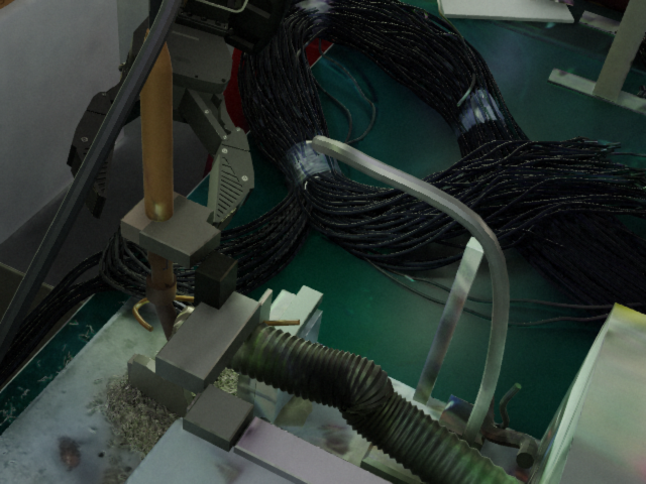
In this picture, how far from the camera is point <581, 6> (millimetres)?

Estimated at 1253 mm.

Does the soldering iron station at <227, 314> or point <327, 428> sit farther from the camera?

Point <327, 428> is the farther one.

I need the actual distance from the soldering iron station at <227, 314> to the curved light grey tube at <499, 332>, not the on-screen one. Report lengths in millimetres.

Around 162 mm, point to point.

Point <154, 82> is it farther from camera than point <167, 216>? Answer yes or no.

No.

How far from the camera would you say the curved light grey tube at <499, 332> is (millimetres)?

It's roughly 479 mm from the lens.

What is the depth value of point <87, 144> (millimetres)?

Maybe 621 mm.

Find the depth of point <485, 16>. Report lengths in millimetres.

I'd say 1186 mm.

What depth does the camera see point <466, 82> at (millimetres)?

Maybe 959 mm.

